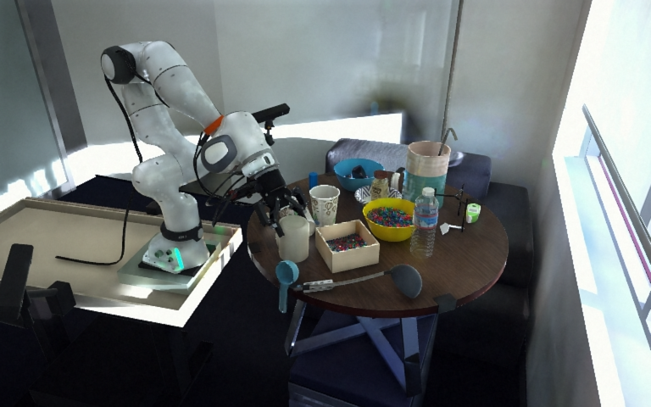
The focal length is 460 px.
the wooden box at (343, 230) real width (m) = 0.16
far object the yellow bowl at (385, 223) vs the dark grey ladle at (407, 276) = yellow bowl
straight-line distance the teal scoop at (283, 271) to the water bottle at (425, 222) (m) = 0.38
